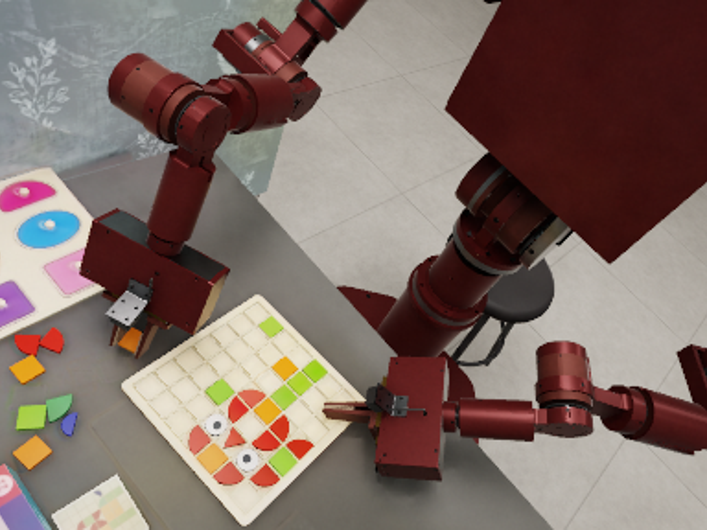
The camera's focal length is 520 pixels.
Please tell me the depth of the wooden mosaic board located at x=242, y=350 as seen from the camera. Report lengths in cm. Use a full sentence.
Looking through the camera, the wooden mosaic board located at x=242, y=350 is about 70.6 centimeters away.
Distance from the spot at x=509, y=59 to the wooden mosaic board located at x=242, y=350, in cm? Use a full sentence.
The segment joining the wooden mosaic board located at x=242, y=350 and the spot at x=509, y=59 has a length of 49.0 centimeters.
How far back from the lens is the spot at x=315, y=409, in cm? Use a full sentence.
The distance between the lens and the spot at x=315, y=409 is 68.9 centimeters.
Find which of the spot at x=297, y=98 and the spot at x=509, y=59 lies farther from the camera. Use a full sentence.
Of the two, the spot at x=297, y=98 and the spot at x=509, y=59, the farther is the spot at x=297, y=98.
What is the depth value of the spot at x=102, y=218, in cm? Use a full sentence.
The distance between the lens and the spot at x=102, y=218 is 56.4 centimeters.
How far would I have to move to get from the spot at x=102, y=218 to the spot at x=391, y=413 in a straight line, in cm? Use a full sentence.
The vector from the spot at x=102, y=218 to the spot at x=391, y=413 has a length of 39.1 centimeters.
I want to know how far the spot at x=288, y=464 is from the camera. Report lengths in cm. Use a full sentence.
The z-distance from the camera to the spot at x=288, y=464 is 63.3 centimeters.
